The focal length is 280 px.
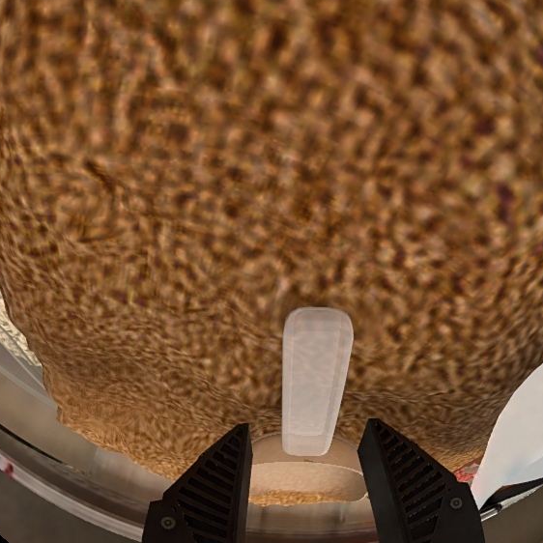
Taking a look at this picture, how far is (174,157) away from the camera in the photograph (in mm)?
66

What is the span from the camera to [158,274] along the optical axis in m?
0.10

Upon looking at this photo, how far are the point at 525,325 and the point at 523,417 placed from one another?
3.3 cm

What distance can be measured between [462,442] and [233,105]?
220mm

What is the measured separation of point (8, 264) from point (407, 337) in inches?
6.21

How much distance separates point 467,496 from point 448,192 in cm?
10.1

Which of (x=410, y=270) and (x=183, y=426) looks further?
(x=183, y=426)

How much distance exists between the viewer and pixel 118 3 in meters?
0.03

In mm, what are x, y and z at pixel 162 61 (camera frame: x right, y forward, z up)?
(-25, 47, 47)

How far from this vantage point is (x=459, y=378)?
89 millimetres

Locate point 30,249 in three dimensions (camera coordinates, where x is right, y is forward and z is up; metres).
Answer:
(-0.089, 0.076, 0.005)

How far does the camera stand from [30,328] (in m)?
0.10

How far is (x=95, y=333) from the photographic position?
111mm

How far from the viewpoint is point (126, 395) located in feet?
0.51

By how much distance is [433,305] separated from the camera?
3.17 inches

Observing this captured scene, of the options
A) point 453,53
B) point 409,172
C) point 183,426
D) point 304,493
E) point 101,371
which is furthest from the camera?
point 304,493

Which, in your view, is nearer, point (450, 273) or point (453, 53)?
point (453, 53)
